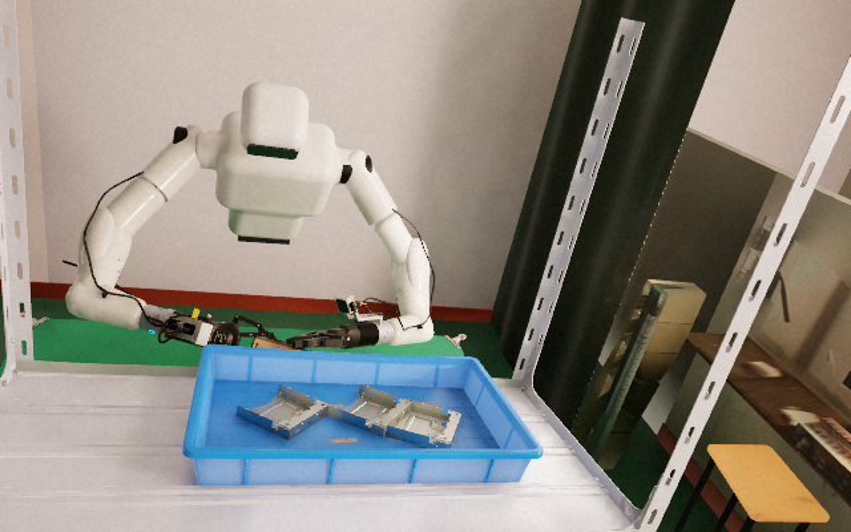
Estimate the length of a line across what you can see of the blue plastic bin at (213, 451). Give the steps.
Actual size ~ 56.3 cm
Opposite edges: (188, 414), (518, 414)
Apparent size = 518 - 188 = 330 px
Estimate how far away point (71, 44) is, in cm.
259.6
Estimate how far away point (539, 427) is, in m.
1.259
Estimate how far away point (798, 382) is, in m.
2.265
